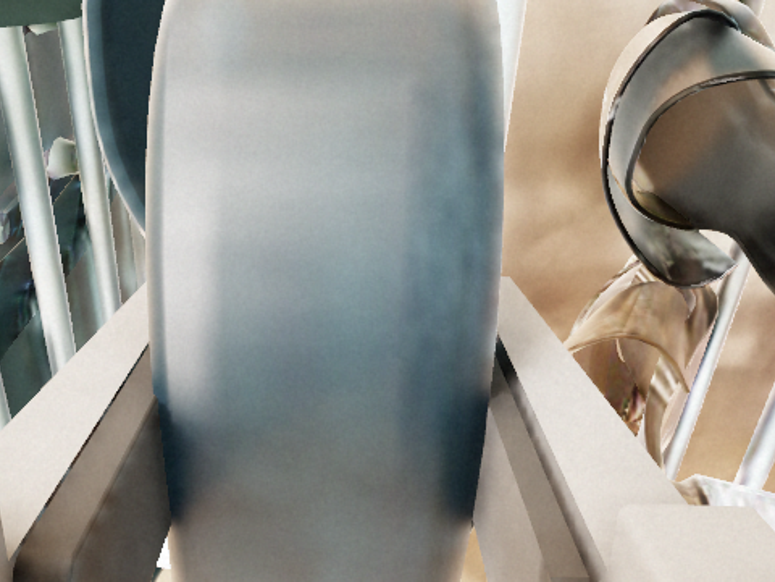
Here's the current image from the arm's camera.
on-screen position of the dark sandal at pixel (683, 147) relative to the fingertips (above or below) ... Above.
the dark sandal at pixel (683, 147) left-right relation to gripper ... Right.
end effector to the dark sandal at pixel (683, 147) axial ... 28.4 centimeters.
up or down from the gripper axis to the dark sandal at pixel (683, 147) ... Down.
